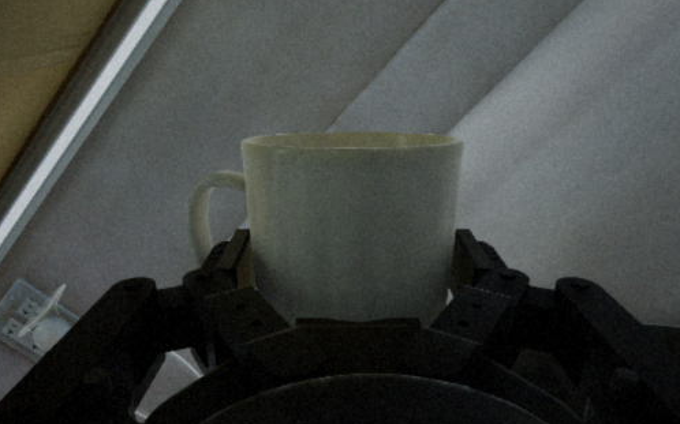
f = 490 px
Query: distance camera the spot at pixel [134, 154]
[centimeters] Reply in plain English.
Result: The depth of the spot at pixel [134, 154] is 58.9 cm.
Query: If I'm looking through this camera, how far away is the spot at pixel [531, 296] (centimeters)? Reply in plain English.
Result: The spot at pixel [531, 296] is at a depth of 14.0 cm.
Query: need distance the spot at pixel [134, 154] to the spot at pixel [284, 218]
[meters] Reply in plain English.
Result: The spot at pixel [134, 154] and the spot at pixel [284, 218] sit about 0.504 m from each other.
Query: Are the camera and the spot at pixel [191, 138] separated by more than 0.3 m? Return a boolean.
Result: true
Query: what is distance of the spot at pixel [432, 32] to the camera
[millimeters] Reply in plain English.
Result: In camera coordinates, the spot at pixel [432, 32] has a depth of 510 mm.
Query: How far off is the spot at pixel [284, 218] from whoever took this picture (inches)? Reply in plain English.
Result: The z-distance from the camera to the spot at pixel [284, 218] is 5.8 in.
